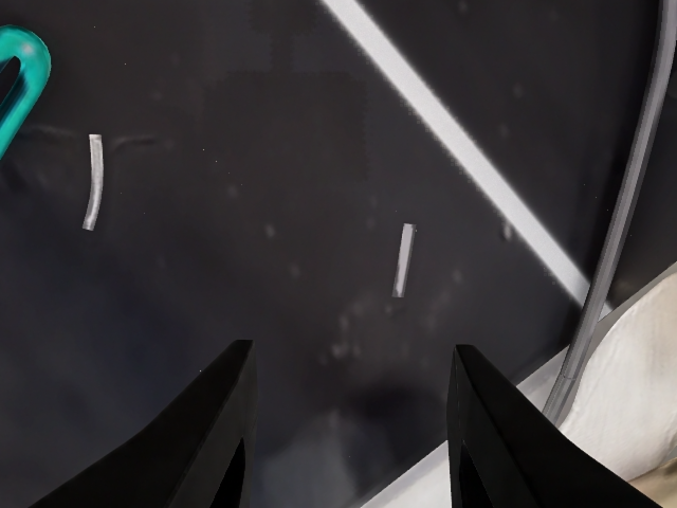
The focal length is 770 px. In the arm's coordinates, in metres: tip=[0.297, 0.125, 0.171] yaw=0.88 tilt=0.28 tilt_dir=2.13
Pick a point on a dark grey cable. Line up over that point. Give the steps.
Dark grey cable: pixel (648, 113)
Going straight down, the gripper lands at: (315, 172)
Error right in the image ≈ 0.108 m
Error up in the image ≈ 0.022 m
Image right, in the arm's axes = (cos(yaw), sin(yaw)) = (cos(0.88), sin(0.88)) = (0.637, 0.771)
Image up, in the arm's axes = (-sin(yaw), cos(yaw)) = (-0.771, 0.637)
Move = error right · image right + error up · image up = 0.108 · (0.637, 0.771) + 0.022 · (-0.771, 0.637) = (0.052, 0.097) m
New position = tip + move = (0.297, 0.125) + (0.052, 0.097) = (0.349, 0.222) m
Distance to move = √(0.052² + 0.097²) = 0.110 m
Lined up already (within 0.02 m)? 0.110 ≥ 0.02, so no
